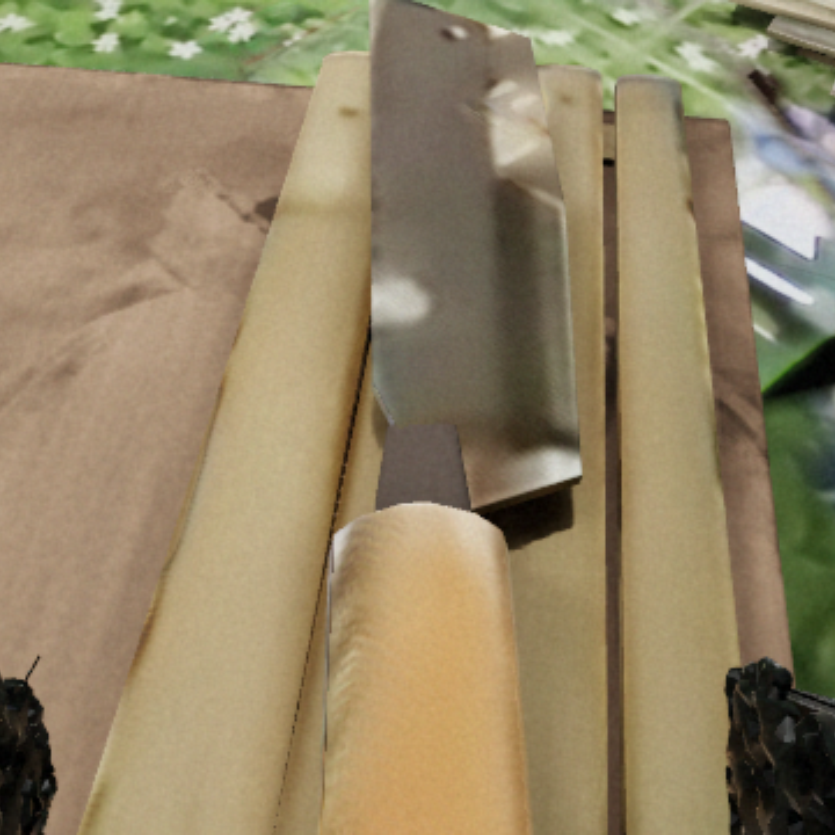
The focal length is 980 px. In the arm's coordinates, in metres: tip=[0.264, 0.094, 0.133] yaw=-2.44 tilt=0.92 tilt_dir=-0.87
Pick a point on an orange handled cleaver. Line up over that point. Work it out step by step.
Orange handled cleaver: at (474, 356)
Spot straight below the gripper: below the picture
Gap right in the picture ~ 0.020 m
Gap up in the picture ~ 0.106 m
Picture right, in the arm's axes = (cos(yaw), sin(yaw)) = (cos(-2.44), sin(-2.44)) = (-0.764, -0.645)
Picture up, in the arm's axes = (-sin(yaw), cos(yaw)) = (0.645, -0.764)
Move = gap right * picture right + gap up * picture up = 0.020 * (-0.764, -0.645) + 0.106 * (0.645, -0.764) = (0.053, -0.094) m
New position = tip + move = (0.264, 0.094) + (0.053, -0.094) = (0.317, 0.000) m
Length of the move = sqrt(0.053**2 + (-0.094)**2) = 0.108 m
Already lined up (within 0.02 m)? 0.108 >= 0.02, so no
